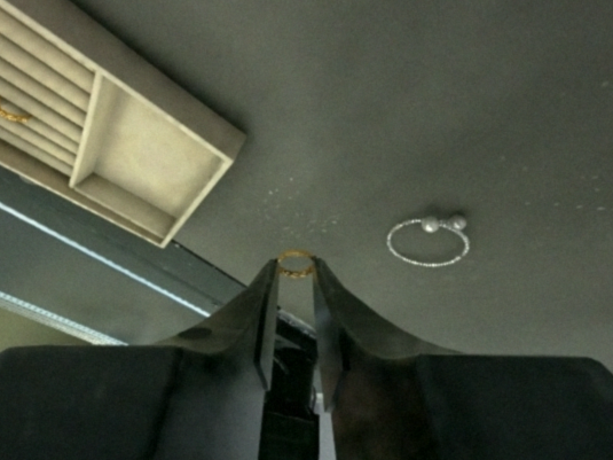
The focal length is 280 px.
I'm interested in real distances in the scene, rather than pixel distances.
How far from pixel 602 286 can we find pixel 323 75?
27.6 cm

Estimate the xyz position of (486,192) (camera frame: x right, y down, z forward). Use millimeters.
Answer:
(115, -25, 190)

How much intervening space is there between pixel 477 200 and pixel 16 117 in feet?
0.993

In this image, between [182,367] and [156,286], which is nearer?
[182,367]

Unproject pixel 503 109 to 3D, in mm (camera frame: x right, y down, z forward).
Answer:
(101, -62, 150)

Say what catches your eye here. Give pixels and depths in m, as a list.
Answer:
- silver bracelet (431, 226): 0.195 m

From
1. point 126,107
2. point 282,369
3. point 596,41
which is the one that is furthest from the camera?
point 282,369

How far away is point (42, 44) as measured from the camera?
0.137m

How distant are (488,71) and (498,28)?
18 mm

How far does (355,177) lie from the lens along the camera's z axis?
0.638ft

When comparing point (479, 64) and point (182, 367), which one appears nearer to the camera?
point (182, 367)

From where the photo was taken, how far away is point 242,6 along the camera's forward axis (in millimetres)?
127

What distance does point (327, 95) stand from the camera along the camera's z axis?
15.5 cm

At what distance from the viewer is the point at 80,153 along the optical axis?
18.2 cm

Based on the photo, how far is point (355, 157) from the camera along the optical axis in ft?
0.599

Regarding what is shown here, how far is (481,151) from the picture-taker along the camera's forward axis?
169mm

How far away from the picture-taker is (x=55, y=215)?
0.277 meters

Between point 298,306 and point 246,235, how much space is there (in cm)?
13.7
